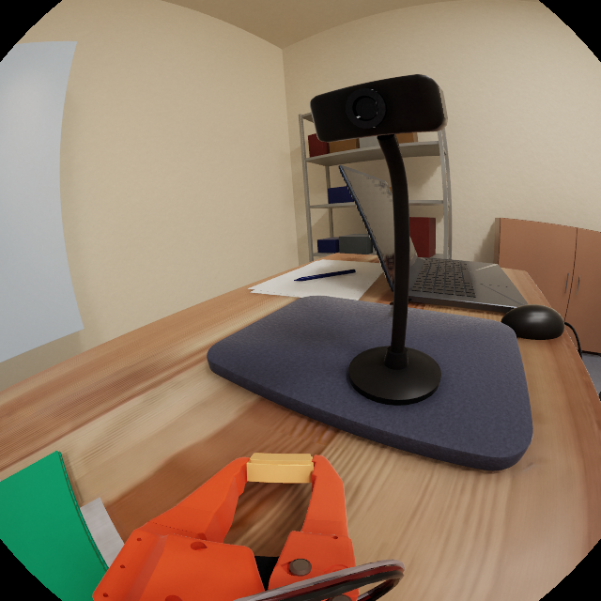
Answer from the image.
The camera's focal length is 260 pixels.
the mouse located at (536, 316) distance to camera (cm) = 22.9
farther item, the spot at (305, 474) vs the spot at (553, 373) = spot at (553, 373)
the yellow toy brick located at (264, 472) camera range (cm) = 10.4
depth to the spot at (535, 286) (cm) = 39.8
nearest pick (the spot at (141, 424), the spot at (315, 485)) = spot at (315, 485)
lens-to-spot at (370, 521) distance (cm) = 10.1
measured depth of the spot at (474, 290) (cm) = 36.6
